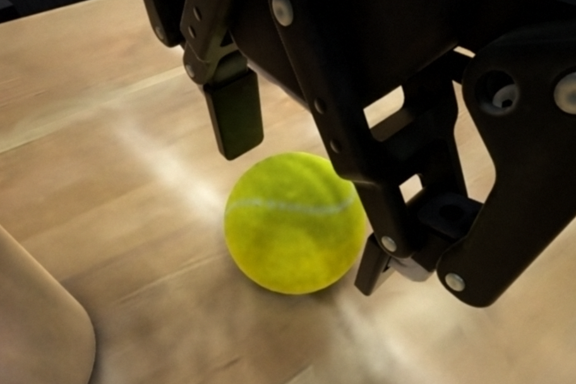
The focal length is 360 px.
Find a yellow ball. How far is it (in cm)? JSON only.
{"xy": [284, 198], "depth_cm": 13.4}
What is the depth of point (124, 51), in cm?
29.4
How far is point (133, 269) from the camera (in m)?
0.183
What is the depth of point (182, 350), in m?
0.161
